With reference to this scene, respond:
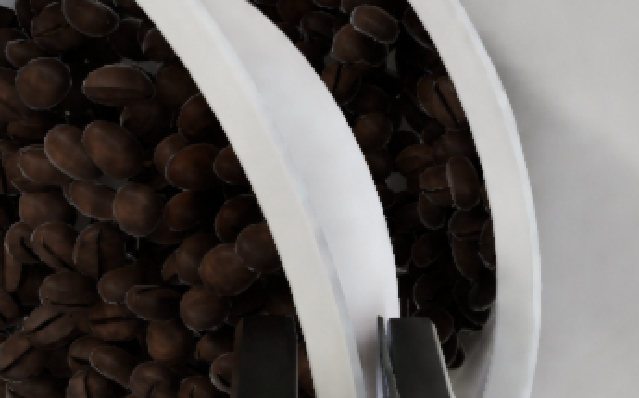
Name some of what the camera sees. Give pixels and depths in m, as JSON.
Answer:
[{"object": "beans", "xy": [162, 286], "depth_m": 0.207}]

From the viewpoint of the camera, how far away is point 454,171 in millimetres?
229

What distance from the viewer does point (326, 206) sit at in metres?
0.161

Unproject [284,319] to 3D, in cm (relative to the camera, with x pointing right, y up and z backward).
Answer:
(-0.5, -1.6, -17.0)

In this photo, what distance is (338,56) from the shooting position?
23.7 centimetres

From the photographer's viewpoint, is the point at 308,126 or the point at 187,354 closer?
the point at 308,126

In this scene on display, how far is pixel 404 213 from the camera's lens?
0.825ft

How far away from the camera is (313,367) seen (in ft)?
0.471

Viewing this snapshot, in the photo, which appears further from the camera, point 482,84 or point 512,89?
point 512,89

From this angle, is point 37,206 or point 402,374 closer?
point 402,374

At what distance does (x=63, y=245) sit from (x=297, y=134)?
0.188 ft

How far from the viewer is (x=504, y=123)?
18.9cm

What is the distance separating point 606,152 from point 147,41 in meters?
0.093

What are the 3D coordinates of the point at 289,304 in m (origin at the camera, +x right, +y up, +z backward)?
(-0.004, -0.016, -0.195)

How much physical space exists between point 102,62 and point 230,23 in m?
0.053

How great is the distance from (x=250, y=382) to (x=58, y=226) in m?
0.063

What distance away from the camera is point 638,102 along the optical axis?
0.773 feet

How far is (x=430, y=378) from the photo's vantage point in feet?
0.505
